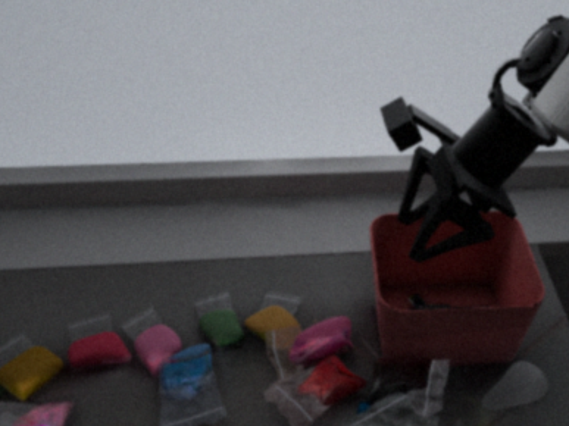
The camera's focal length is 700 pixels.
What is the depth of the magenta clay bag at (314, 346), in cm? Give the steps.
True size: about 8.8 cm
Endpoints: (267, 356), (349, 340)
Size in pixels = sqrt((349 - 267)^2 + (356 - 340)^2) = 84 px
Depth = focal length * true size / size in pixels = 700 * 8.8 / 84 = 73.3 cm
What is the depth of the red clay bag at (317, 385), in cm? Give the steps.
True size: about 8.1 cm
Endpoints: (280, 412), (345, 365)
Size in pixels = sqrt((345 - 280)^2 + (412 - 365)^2) = 80 px
Depth = focal length * true size / size in pixels = 700 * 8.1 / 80 = 70.9 cm
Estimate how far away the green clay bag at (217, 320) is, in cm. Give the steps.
True size: about 4.1 cm
Endpoints: (200, 327), (236, 314)
Size in pixels = sqrt((236 - 200)^2 + (327 - 314)^2) = 38 px
Depth = focal length * true size / size in pixels = 700 * 4.1 / 38 = 75.5 cm
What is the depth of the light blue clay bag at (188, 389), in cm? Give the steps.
True size: about 5.5 cm
Endpoints: (160, 396), (215, 383)
Size in pixels = sqrt((215 - 160)^2 + (396 - 383)^2) = 57 px
Depth = focal length * true size / size in pixels = 700 * 5.5 / 57 = 67.5 cm
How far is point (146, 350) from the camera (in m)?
0.73
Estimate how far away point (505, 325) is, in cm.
70.3
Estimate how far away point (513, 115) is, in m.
0.59
